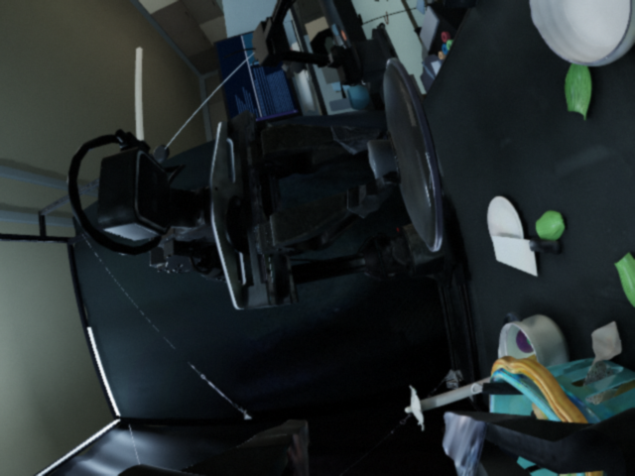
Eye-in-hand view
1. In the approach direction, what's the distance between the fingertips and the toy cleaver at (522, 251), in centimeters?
Roughly 25.1 centimeters.
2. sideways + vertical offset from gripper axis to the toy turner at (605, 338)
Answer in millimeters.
276 millimeters to the right and 15 millimeters down.
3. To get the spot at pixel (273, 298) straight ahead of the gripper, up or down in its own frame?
Up.
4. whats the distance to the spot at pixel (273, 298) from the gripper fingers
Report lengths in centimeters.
Roughly 11.6 centimeters.
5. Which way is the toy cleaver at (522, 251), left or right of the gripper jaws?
Right.
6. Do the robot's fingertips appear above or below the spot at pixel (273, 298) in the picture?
Below.
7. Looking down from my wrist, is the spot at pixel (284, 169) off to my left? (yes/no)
Yes.
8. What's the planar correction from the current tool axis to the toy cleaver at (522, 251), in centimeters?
25.9 centimeters to the right and 9.2 centimeters up.
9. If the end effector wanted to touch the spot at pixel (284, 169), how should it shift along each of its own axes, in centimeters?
4.7 centimeters to the left, 14.1 centimeters up and 10.8 centimeters forward.
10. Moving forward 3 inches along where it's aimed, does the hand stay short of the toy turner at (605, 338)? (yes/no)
Yes.
